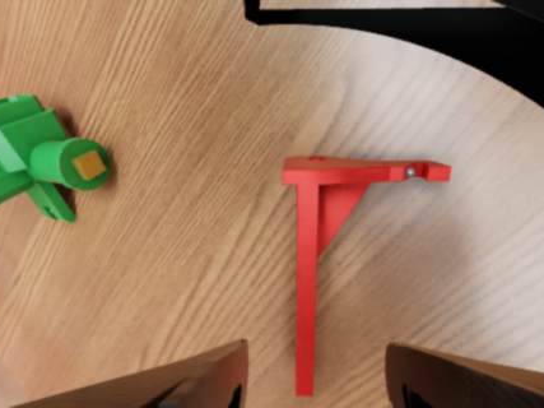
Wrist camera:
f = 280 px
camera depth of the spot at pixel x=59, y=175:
20.3 cm.
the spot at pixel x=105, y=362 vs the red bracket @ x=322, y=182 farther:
The spot at pixel x=105, y=362.
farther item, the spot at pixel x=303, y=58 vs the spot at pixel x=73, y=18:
The spot at pixel x=73, y=18.
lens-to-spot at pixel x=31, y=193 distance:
24.4 cm.
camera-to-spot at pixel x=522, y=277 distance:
13.2 cm.
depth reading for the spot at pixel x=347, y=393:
17.7 cm.
